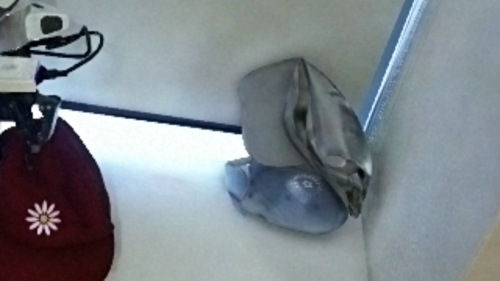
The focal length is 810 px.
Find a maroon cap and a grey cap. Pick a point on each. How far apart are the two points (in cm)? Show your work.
Maroon cap: pixel (71, 245), depth ≈ 104.6 cm
Grey cap: pixel (292, 133), depth ≈ 127.1 cm
Gap in the image plane ≈ 35.2 cm
Depth gap = 127.1 - 104.6 = 22.5 cm
Total distance = √(gap in the image plane² + depth gap²) = √(35.2² + 22.5²) = 41.8 cm
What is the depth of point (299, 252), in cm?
121.2
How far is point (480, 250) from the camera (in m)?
0.83
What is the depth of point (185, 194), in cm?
127.7
